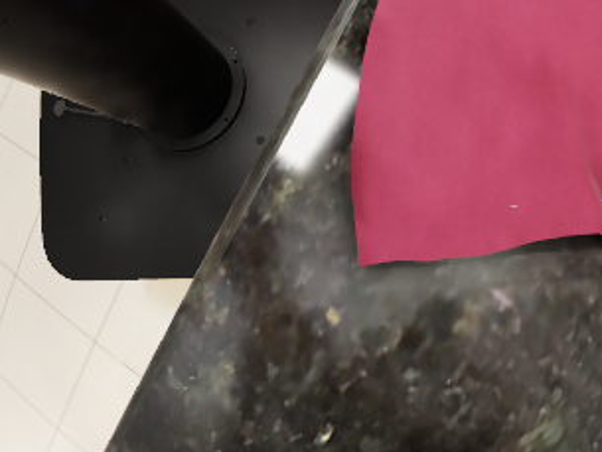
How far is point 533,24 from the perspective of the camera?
135mm

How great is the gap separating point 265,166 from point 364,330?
0.066 metres

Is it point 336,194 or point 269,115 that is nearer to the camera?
point 336,194

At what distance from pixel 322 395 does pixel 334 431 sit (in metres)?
0.015

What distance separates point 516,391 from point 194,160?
0.563 m

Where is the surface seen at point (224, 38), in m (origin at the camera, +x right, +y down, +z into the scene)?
(-0.107, -0.284, 0.622)

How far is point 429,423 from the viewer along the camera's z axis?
0.467ft

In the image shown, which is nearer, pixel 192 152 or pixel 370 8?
pixel 370 8

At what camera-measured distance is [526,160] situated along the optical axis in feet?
0.430

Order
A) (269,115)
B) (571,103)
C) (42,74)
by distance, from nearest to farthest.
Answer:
(571,103) < (42,74) < (269,115)

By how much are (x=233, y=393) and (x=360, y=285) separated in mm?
61

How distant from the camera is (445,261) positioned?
0.469ft

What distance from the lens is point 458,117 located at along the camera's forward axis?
0.139 m

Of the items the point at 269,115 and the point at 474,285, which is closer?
the point at 474,285

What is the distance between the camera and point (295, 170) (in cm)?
15.2

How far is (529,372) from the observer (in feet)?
0.448

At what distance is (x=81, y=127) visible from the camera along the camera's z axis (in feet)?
2.180

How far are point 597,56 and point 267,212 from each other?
5.38 inches

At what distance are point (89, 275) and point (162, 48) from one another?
1.366 ft

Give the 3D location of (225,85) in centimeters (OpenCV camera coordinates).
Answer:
(-9.8, -19.3, 58.2)

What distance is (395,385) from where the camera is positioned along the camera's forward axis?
14.5cm

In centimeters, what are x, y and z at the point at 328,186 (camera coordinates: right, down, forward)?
(0.9, -1.3, 15.0)

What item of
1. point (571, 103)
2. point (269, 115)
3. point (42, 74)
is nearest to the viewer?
point (571, 103)
